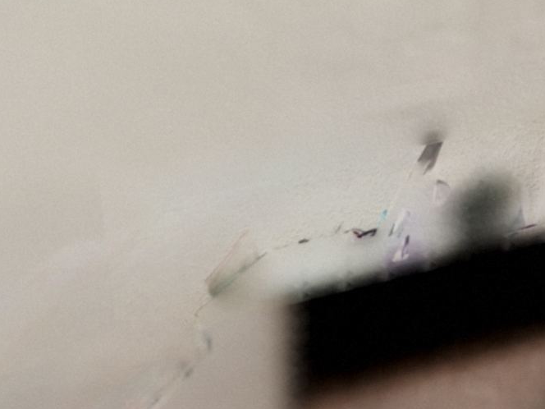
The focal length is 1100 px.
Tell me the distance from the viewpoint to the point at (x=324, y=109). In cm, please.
Roughly 210 cm

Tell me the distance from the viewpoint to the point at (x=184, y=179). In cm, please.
Roughly 207 cm

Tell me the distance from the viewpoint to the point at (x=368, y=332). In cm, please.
Roughly 247 cm

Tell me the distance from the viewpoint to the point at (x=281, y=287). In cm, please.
Roughly 231 cm

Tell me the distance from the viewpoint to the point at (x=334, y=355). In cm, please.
Roughly 247 cm

